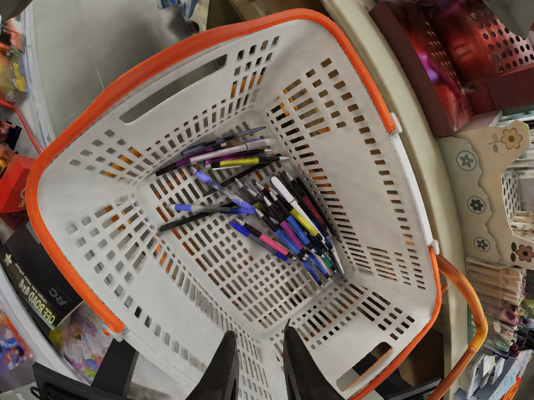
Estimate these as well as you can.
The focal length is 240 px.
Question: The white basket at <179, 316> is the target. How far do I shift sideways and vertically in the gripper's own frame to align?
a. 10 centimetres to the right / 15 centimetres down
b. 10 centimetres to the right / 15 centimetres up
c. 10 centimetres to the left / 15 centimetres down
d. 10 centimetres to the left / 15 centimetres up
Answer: c

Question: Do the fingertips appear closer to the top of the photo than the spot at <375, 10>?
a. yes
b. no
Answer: b

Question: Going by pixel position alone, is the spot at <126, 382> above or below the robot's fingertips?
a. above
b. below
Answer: b

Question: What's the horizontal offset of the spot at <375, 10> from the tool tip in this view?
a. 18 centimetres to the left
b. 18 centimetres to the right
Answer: b

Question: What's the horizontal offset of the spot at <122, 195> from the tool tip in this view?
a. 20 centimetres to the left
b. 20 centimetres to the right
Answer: a

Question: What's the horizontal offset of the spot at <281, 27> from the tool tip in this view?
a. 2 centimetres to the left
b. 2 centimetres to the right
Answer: b

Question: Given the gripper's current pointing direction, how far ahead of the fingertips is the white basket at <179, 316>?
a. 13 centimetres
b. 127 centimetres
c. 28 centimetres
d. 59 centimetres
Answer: a

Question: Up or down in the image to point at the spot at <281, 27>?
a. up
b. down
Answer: a

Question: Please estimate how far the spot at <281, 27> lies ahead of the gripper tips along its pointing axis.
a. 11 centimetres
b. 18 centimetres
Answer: b

